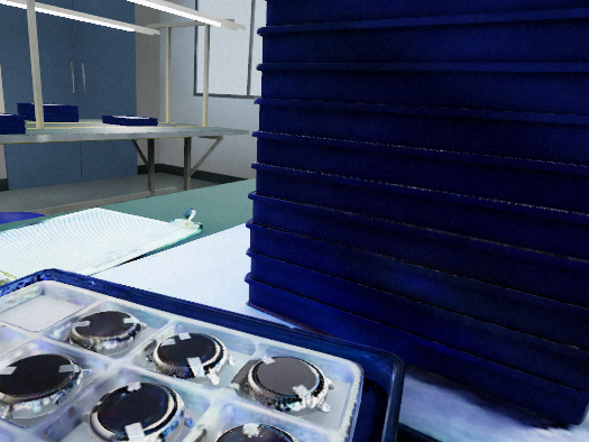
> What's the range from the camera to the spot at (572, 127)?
270mm
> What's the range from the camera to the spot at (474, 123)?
295mm
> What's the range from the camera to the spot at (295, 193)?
373mm
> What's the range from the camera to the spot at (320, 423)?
223mm
